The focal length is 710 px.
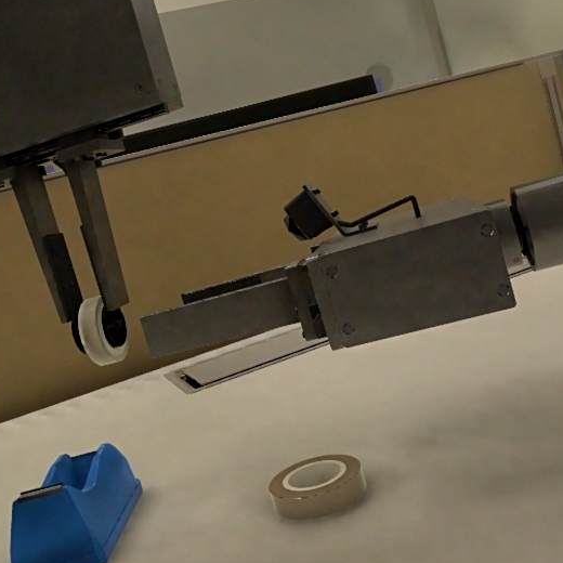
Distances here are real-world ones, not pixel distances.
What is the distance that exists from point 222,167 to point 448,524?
0.675 m

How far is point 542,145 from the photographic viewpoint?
3.608ft

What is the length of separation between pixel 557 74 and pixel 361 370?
2.383 feet

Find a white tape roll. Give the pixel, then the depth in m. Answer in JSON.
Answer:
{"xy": [87, 319], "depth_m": 0.403}

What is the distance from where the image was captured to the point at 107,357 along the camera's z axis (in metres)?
0.408

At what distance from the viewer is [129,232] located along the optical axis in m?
0.891

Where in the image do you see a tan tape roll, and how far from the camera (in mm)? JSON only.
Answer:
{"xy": [337, 486], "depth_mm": 368}

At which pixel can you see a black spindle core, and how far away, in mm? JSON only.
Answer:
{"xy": [115, 338], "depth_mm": 420}

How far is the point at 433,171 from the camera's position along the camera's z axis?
1.036 meters

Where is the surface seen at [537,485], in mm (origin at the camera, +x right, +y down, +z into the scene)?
(121, 96, 340)

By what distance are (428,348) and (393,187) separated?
16.87 inches

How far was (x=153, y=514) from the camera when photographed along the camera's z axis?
0.432m

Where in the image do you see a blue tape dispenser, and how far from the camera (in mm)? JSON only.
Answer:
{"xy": [77, 521], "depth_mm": 380}

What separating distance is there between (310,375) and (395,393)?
13.4 cm

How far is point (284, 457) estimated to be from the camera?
1.530ft

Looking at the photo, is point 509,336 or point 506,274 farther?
point 509,336

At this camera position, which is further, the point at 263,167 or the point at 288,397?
the point at 263,167

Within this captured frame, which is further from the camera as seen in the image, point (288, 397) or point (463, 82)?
point (463, 82)

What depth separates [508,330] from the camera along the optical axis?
0.618 m

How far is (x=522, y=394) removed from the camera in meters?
0.461

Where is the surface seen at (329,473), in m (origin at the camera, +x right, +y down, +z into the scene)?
(0.027, 0.109, 0.404)
